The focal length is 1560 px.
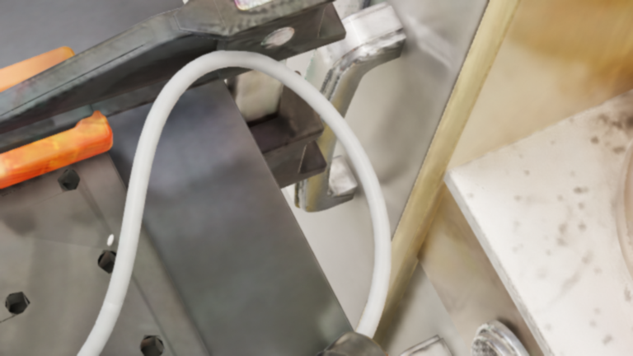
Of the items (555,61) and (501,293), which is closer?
(555,61)

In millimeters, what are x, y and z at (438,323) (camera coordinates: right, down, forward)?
(57, 68, 727)

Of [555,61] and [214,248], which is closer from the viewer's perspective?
[214,248]

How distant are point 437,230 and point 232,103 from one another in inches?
9.89

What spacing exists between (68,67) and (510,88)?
0.22 meters

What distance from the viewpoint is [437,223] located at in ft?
2.18

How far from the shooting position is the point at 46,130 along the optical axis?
401mm

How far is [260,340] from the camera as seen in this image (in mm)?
407

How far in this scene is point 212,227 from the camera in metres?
0.42

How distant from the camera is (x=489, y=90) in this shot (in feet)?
1.82

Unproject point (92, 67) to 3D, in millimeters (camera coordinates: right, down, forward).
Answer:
(-56, -28, 391)

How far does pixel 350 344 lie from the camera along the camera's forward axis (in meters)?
0.38

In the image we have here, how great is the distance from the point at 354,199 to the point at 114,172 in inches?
13.59

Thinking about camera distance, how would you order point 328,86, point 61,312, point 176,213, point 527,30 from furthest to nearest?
point 328,86, point 527,30, point 176,213, point 61,312

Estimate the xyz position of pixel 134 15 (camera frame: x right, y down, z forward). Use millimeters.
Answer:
(-51, -46, 441)

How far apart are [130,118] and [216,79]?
0.099 ft

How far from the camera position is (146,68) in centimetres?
39.9

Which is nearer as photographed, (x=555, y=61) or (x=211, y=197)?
(x=211, y=197)

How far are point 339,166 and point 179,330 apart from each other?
13.59 inches

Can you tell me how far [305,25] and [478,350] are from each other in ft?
0.89

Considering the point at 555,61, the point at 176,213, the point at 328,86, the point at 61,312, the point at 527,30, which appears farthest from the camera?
the point at 328,86

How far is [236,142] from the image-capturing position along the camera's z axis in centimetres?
42.8

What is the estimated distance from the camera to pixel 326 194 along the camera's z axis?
28.27 inches
